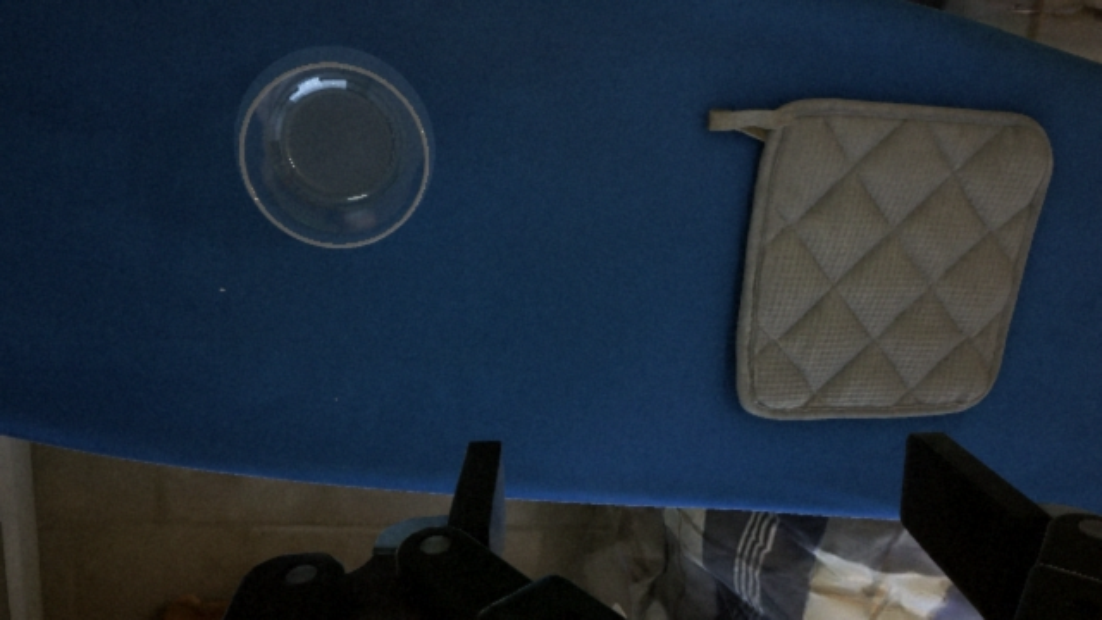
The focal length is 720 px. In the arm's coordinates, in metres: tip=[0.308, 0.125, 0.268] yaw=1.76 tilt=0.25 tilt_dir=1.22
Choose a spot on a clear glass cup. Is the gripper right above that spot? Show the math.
Clear glass cup: pixel (334, 145)
Spot straight below the gripper: (509, 203)
Offset right in the picture: about -0.090 m
Offset up in the picture: about 0.039 m
Picture right, in the arm's axes = (cos(yaw), sin(yaw)) = (cos(1.76), sin(1.76)) = (-0.188, 0.982)
Picture up, in the arm's axes = (-sin(yaw), cos(yaw)) = (-0.982, -0.188)
Move = offset right * picture right + offset up * picture up = -0.090 * (-0.188, 0.982) + 0.039 * (-0.982, -0.188) = (-0.021, -0.096) m
Goal = tip + move = (0.308, 0.125) + (-0.021, -0.096) = (0.287, 0.029) m
Distance to move = sqrt((-0.021)^2 + (-0.096)^2) = 0.098 m
Lined up (within 0.02 m)? 0.098 >= 0.02, so no
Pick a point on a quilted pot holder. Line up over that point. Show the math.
Quilted pot holder: pixel (879, 305)
Spot straight below the gripper: (509, 203)
Offset right in the picture: about 0.239 m
Offset up in the picture: about -0.082 m
Picture right, in the arm's axes = (cos(yaw), sin(yaw)) = (cos(1.76), sin(1.76)) = (-0.188, 0.982)
Picture up, in the arm's axes = (-sin(yaw), cos(yaw)) = (-0.982, -0.188)
Move = offset right * picture right + offset up * picture up = 0.239 * (-0.188, 0.982) + (-0.082) * (-0.982, -0.188) = (0.036, 0.250) m
Goal = tip + move = (0.308, 0.125) + (0.036, 0.250) = (0.344, 0.375) m
Distance to move = sqrt(0.036^2 + 0.250^2) = 0.253 m
Lined up before moving (within 0.02 m)? 0.253 >= 0.02, so no
